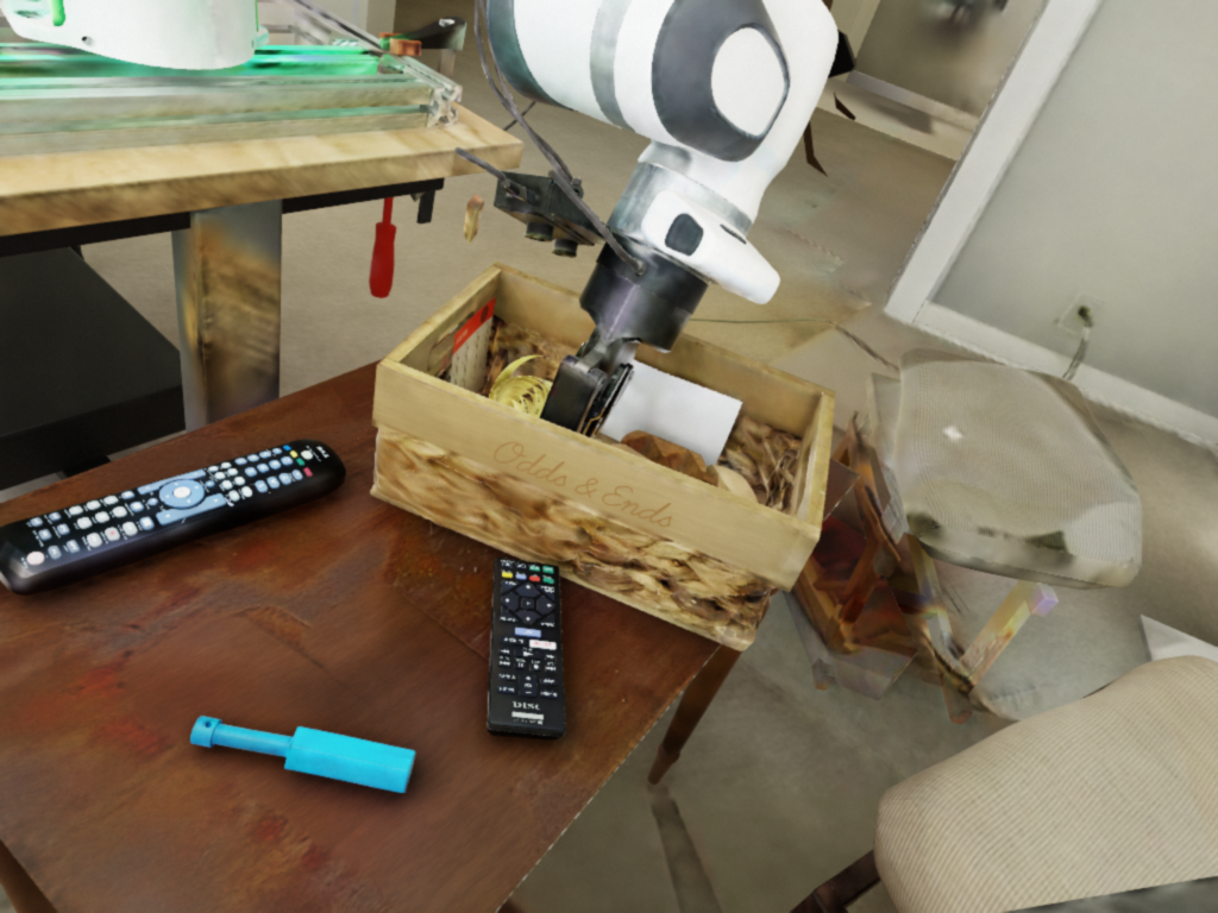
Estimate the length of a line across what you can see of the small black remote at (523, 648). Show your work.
Physical size ≈ 4.5 cm
Endpoints: (490, 647), (562, 650)
Apparent size = √((562 − 490)² + (650 − 647)²) = 72 px
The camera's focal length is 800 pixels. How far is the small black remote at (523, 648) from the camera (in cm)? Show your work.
Distance = focal length × physical size / apparent size = 800 × 4.5 / 72 = 50.0 cm
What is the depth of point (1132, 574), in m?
1.14
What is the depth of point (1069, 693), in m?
1.48
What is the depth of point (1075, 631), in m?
1.62
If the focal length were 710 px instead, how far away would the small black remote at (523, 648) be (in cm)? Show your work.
Distance = focal length × physical size / apparent size = 710 × 4.5 / 72 = 44.4 cm
